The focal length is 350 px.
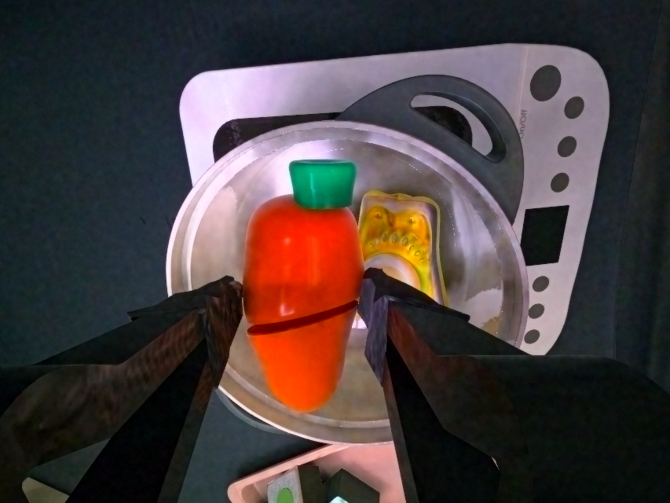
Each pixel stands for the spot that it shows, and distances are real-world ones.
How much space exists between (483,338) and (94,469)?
0.08 metres

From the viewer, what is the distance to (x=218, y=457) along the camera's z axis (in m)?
0.29

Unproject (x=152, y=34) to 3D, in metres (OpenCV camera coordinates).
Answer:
(-0.095, -0.112, 0.181)

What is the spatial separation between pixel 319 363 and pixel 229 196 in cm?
7.0

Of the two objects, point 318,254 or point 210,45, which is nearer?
point 318,254

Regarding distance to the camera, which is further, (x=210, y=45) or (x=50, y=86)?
(x=50, y=86)

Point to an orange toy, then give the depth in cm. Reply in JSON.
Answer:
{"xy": [290, 272], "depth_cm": 9.1}

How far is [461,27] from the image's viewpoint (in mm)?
161

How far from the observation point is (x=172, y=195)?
21.3cm

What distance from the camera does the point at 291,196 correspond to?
10.1 cm

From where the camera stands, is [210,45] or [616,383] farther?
[210,45]

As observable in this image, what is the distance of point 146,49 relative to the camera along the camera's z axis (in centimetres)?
18.4

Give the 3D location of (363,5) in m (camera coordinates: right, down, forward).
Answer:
(0.013, -0.113, 0.164)

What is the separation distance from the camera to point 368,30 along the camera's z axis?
167 millimetres

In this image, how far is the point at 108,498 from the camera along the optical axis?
0.218 feet

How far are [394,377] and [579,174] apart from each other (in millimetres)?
129

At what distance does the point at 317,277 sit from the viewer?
0.09m

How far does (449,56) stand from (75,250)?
25.6cm
